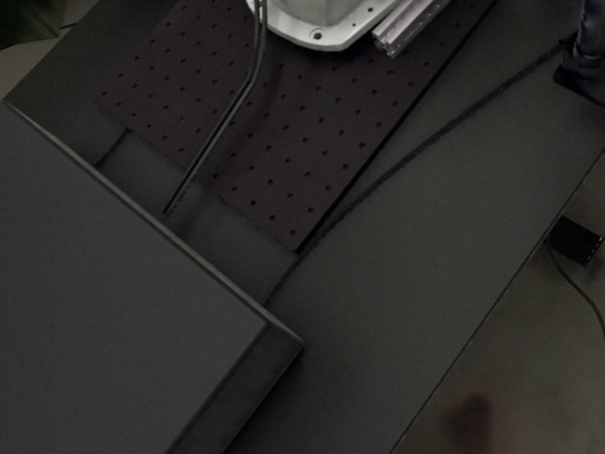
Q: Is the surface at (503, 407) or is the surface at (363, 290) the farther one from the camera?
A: the surface at (503, 407)
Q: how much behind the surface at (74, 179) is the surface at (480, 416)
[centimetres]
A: approx. 71.1 centimeters
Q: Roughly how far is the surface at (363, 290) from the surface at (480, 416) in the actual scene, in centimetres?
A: approx. 84.7 centimeters
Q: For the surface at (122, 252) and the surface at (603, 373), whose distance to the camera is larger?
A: the surface at (603, 373)
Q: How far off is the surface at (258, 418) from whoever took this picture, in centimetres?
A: approx. 53.6 centimeters
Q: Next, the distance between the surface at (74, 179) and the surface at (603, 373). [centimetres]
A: approx. 108.6 centimeters
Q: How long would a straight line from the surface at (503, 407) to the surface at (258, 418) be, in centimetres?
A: approx. 87.1 centimeters
